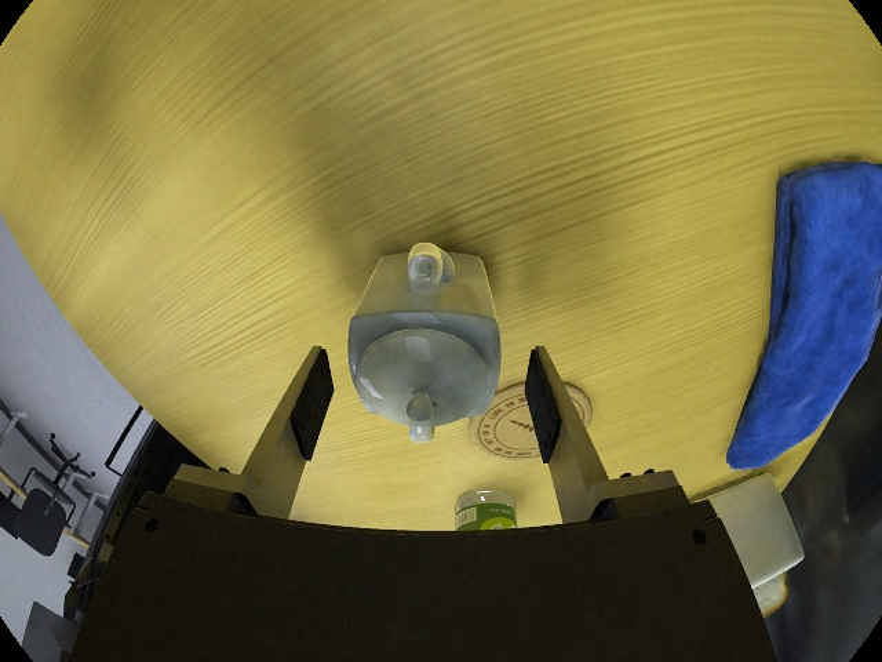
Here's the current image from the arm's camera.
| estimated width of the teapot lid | 0.054 m |
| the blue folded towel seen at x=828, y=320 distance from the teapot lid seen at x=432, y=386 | 0.327 m |
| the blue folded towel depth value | 0.174 m |
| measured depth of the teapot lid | 0.142 m |
